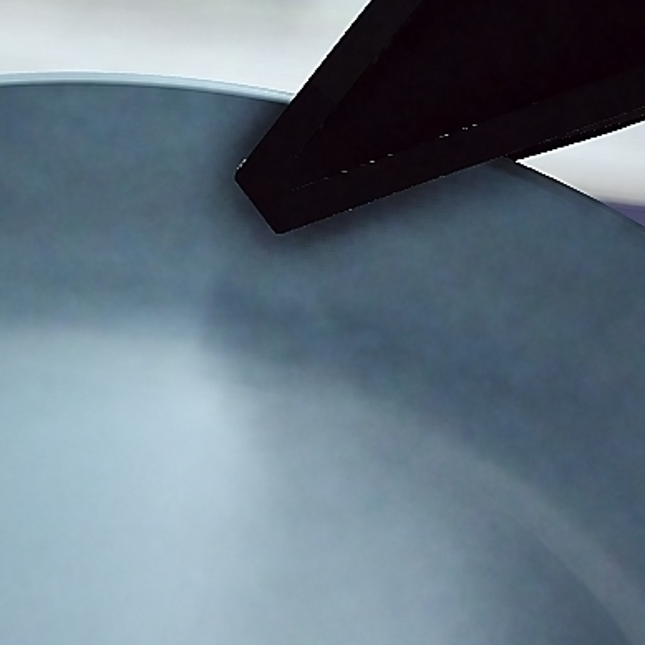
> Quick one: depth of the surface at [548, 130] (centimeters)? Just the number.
23.0
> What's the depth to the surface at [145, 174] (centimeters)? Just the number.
24.9
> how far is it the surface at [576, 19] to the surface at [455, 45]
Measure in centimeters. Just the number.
1.6
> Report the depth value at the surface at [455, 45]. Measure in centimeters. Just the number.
23.7
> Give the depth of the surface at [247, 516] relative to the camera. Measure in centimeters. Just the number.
22.7
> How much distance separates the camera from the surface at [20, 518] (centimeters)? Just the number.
22.3
